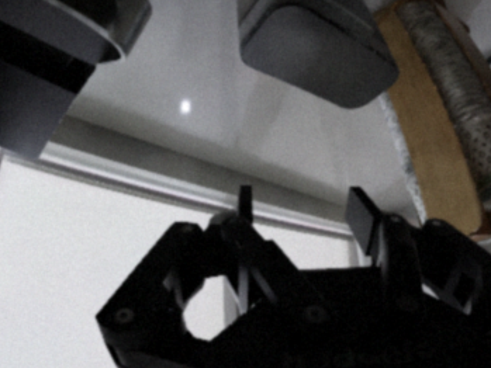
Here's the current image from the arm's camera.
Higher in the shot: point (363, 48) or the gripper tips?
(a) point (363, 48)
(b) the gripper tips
(a) point (363, 48)
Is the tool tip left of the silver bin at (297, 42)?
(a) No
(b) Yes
(b) Yes
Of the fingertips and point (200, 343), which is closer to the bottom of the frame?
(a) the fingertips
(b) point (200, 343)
(b) point (200, 343)
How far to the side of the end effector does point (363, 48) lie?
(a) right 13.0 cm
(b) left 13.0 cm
(a) right 13.0 cm
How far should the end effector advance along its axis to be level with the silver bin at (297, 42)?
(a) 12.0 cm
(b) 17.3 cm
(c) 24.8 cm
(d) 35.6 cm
(c) 24.8 cm
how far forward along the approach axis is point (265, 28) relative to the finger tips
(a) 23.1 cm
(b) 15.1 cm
(a) 23.1 cm
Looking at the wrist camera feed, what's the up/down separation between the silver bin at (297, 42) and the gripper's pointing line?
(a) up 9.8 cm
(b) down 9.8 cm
(a) up 9.8 cm
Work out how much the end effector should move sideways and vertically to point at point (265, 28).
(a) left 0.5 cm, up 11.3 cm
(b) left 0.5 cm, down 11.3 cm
(a) left 0.5 cm, up 11.3 cm
